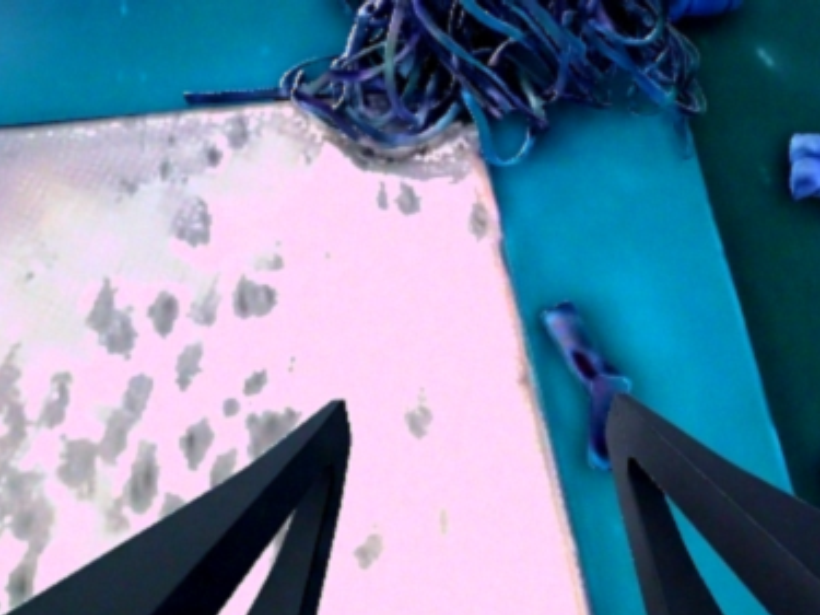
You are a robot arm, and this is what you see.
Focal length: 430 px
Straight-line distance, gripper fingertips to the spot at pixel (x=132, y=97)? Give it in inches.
8.4 in

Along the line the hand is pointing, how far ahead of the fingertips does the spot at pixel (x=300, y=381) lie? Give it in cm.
5.0 cm

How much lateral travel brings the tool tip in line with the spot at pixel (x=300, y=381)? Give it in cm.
Left: 6.7 cm

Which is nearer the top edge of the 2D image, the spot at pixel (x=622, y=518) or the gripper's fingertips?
The gripper's fingertips

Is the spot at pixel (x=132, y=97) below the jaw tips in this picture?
No

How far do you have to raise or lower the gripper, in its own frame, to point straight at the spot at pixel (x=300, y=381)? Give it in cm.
Down: 3.2 cm

